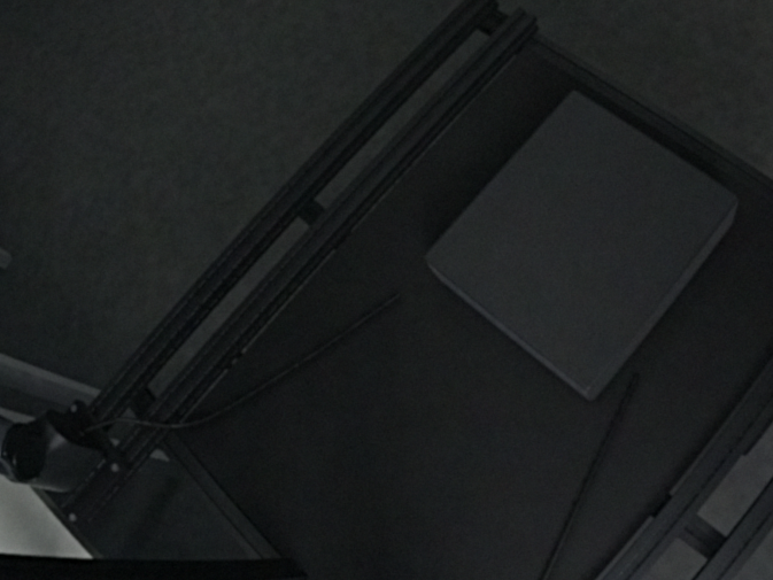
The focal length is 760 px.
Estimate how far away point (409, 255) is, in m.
0.890
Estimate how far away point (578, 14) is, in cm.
190.5
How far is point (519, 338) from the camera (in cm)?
75.8
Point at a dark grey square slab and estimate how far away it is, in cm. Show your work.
Pixel: (598, 252)
Opposite edges: (504, 332), (657, 142)
Apparent size = sqrt((657 - 504)^2 + (332 - 142)^2) = 244 px
Real size ≈ 26.4 cm
Distance = focal length * real size / apparent size = 760 * 26.4 / 244 = 82.2 cm
